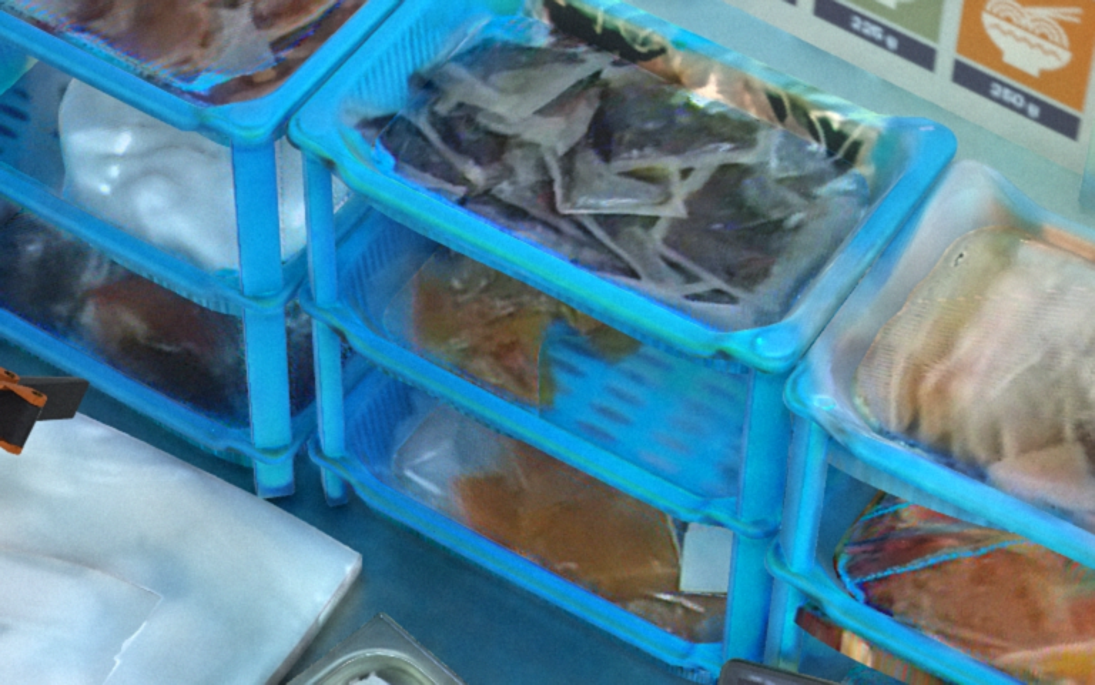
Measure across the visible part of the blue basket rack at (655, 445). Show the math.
Actual size ≈ 33.9 cm
Edges: (463, 554), (665, 20)
Apparent size = √((665 - 463)² + (554 - 20)²) = 571 px
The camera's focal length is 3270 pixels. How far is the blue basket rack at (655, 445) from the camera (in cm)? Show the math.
Depth = focal length × actual size / apparent size = 3270 × 33.9 / 571 = 194.1 cm
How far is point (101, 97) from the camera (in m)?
1.930
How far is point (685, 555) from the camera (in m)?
1.910
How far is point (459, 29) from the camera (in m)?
1.802
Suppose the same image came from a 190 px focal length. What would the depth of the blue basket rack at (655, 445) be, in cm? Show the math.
Depth = focal length × actual size / apparent size = 190 × 33.9 / 571 = 11.3 cm
